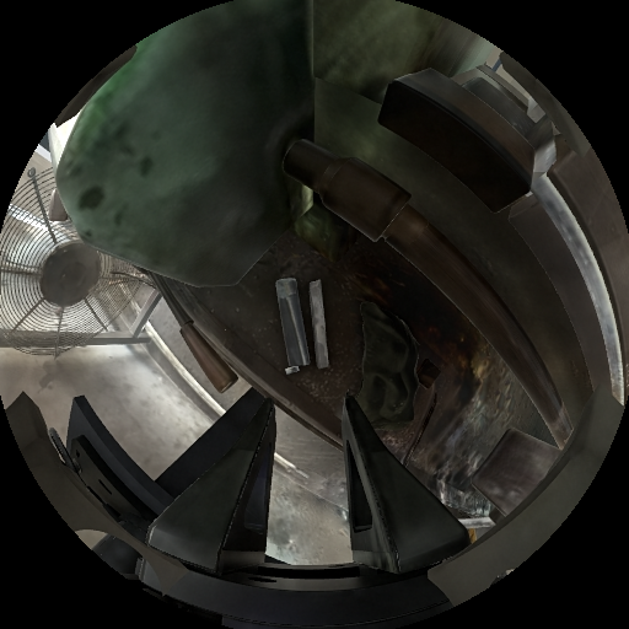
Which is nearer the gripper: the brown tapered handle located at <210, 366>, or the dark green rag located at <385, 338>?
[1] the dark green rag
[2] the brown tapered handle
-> 2
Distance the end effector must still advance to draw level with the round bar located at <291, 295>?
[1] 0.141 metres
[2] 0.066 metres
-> 1
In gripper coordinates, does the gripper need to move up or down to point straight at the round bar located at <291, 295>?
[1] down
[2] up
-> 1
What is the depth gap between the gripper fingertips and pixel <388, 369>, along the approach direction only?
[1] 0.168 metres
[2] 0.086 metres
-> 2
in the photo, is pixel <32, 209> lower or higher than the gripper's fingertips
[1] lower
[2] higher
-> 2
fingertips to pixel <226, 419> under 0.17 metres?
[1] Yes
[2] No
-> 2
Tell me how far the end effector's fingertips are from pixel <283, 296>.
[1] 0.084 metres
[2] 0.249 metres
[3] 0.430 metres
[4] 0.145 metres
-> 4
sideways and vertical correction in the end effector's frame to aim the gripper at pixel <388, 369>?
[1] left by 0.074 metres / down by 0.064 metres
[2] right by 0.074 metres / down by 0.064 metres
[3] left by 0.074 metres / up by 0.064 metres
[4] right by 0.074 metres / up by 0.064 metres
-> 2
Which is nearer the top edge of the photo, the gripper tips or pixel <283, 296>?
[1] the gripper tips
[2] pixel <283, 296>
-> 2
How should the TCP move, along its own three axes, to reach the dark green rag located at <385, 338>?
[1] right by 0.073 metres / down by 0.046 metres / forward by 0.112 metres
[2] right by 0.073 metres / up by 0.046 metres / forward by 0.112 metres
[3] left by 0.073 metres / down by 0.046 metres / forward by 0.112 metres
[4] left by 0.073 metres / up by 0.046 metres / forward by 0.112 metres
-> 1
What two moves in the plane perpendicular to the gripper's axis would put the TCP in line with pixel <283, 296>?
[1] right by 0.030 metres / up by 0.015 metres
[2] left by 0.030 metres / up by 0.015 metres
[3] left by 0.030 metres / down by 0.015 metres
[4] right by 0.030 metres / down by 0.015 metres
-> 3
